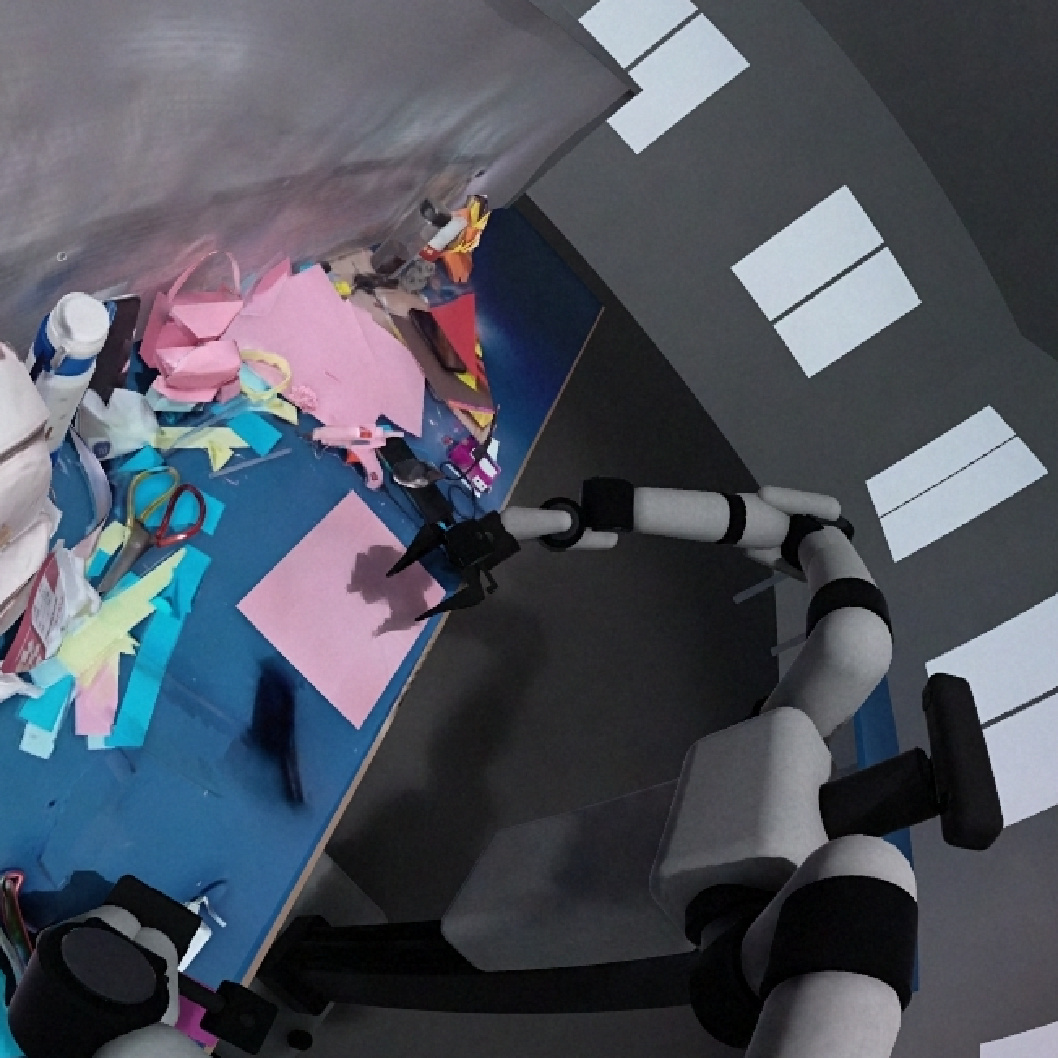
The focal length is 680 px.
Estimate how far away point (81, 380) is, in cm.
55.7
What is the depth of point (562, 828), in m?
0.658
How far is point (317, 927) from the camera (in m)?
1.031
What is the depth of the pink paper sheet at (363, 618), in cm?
91.1
